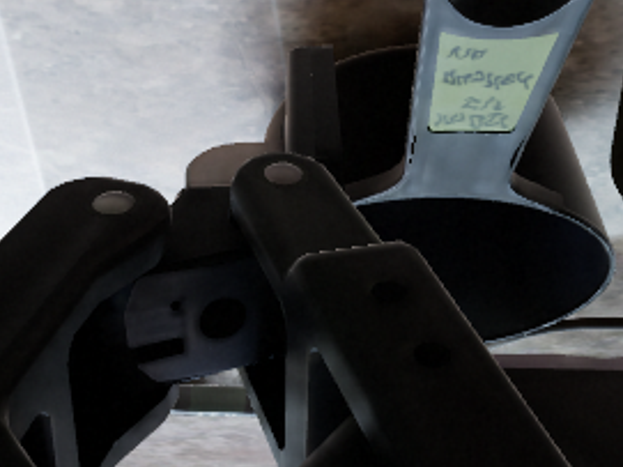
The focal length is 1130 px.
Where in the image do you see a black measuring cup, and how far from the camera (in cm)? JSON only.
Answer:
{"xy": [444, 136], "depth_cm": 18.0}

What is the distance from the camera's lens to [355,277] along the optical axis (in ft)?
0.33

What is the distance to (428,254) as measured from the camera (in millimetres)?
286

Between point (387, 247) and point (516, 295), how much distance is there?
17.4 cm

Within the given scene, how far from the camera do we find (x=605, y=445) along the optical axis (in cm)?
9.2

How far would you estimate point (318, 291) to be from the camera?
0.323ft

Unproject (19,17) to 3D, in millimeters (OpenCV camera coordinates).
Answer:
(-57, -42, 217)

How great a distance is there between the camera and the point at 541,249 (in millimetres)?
266

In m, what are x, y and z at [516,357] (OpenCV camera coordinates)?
(0.019, 0.011, 0.103)

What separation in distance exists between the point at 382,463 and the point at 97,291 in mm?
37

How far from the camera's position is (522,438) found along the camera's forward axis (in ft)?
0.27

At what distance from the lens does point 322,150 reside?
13.4 centimetres

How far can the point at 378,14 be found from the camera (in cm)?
21.7
